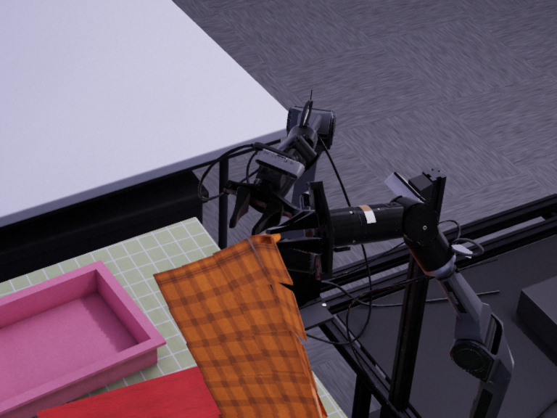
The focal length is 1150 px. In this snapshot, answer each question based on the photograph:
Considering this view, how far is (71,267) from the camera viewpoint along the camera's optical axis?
2549mm

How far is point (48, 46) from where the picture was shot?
330.5cm

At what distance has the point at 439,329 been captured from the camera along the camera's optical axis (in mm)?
2502

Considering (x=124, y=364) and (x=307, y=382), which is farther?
(x=124, y=364)

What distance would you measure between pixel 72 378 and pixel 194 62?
1.309 m

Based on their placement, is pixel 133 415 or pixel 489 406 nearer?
pixel 489 406

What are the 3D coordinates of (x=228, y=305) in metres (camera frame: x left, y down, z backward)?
(0.078, 0.151, -1.806)

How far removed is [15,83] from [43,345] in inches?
40.74

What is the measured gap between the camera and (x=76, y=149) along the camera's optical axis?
2924mm

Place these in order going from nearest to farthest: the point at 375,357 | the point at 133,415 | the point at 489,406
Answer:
the point at 489,406
the point at 133,415
the point at 375,357

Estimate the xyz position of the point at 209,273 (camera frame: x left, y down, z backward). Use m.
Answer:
(0.108, 0.100, -1.801)

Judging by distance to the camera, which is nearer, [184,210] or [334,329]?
[334,329]

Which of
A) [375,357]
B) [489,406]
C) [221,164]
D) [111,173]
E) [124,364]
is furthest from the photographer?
[221,164]

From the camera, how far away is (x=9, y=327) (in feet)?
7.840

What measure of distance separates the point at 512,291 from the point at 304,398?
94.3 centimetres

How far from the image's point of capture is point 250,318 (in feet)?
5.868

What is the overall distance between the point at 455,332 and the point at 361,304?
2.400 ft

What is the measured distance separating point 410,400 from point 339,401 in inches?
37.51

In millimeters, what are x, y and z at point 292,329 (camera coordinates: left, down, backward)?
(-21, 178, -1705)

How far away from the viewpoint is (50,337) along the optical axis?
7.781 feet

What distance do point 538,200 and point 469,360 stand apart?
43.12 inches

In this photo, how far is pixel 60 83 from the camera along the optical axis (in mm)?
3157

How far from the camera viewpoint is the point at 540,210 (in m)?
2.818
